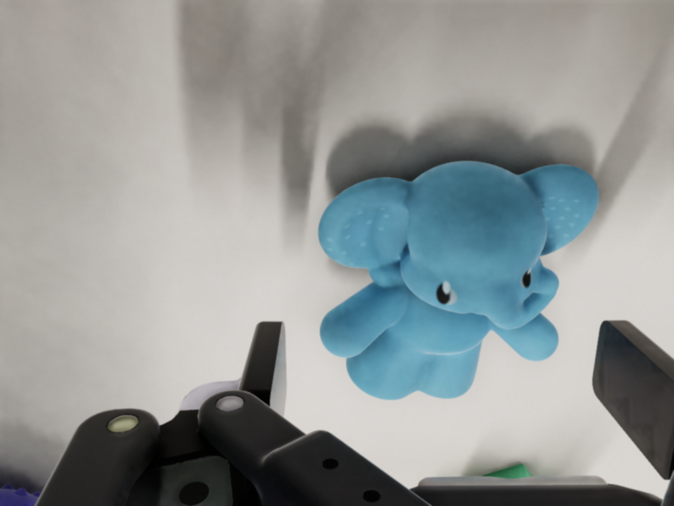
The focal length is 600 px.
Question: Which lies at a shorter distance from the camera: the spot at (454, 478) or the spot at (43, 133)?
Answer: spot at (454, 478)

Question: Which lies at a shorter distance from the camera: the spot at (477, 436) or the spot at (437, 1)?
Answer: spot at (437, 1)

Question: Which lies at a shorter distance from the camera: the light blue toy located at (480, 225) or the spot at (108, 201)?
Answer: light blue toy located at (480, 225)

Question: Which lies at a shorter distance from the camera: the spot at (87, 481) or the spot at (422, 91)?
Answer: spot at (87, 481)

Question: How far is the spot at (87, 481) located from the light blue toy located at (480, 225), in centimeters? Digits only.
Answer: 10.1

Question: How far is the spot at (43, 133) to the spot at (477, 436), in centimeters? Digits only.
Answer: 20.5

